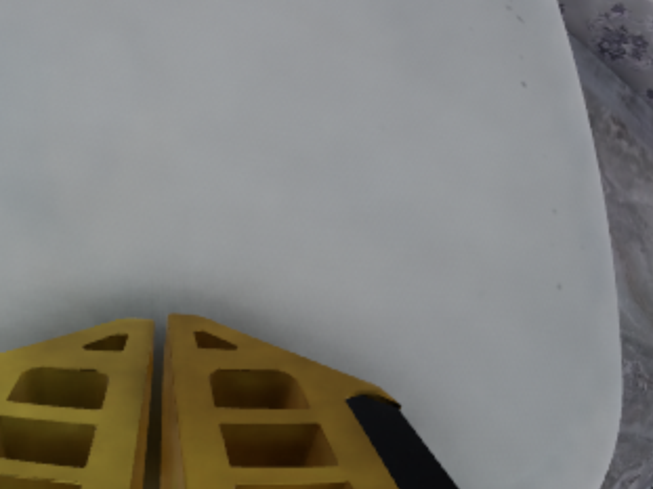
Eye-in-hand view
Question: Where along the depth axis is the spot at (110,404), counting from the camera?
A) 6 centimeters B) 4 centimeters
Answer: A

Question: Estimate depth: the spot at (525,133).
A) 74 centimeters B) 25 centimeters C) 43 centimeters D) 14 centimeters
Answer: D

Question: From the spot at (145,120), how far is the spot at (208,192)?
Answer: 2 centimeters

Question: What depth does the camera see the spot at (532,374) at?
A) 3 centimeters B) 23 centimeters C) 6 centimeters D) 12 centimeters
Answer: D

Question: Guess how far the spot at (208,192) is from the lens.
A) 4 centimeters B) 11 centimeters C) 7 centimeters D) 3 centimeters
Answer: B

